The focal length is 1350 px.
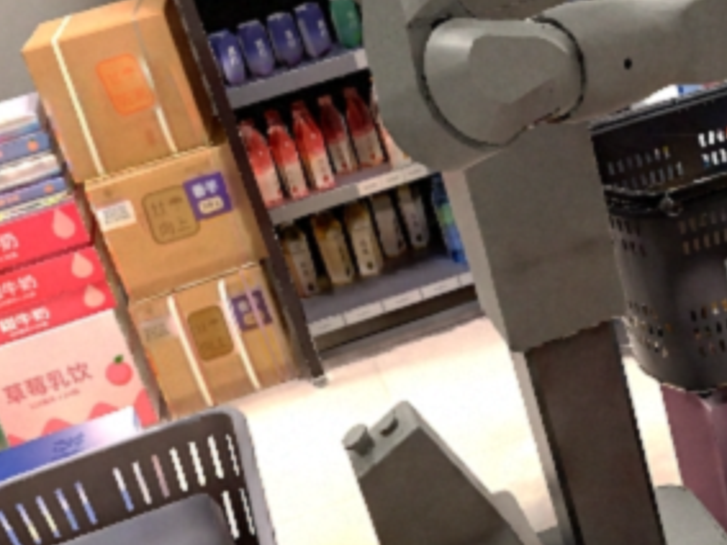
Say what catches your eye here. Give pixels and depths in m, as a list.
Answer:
- carton (111, 73): 3.179 m

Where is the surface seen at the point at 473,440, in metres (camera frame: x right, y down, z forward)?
(0.240, 0.366, 2.927)

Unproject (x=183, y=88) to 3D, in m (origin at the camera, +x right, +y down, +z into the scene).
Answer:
(-0.411, -0.424, 3.203)

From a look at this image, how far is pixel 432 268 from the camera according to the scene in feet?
11.354

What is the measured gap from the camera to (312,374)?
338.8 centimetres

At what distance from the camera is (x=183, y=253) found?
3.315 m

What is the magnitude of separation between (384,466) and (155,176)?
1.683 m

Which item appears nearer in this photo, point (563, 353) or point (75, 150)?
point (563, 353)

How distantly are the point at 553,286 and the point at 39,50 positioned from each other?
1872 millimetres

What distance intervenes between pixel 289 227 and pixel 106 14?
668 mm

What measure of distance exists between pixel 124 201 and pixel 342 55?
615 millimetres

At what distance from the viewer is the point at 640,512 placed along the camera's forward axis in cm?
178.2

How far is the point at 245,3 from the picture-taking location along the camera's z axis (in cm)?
346.0

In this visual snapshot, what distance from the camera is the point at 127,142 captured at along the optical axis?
3240 mm

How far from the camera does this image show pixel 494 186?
5.096ft

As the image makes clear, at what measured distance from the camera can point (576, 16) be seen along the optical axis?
116.8 centimetres
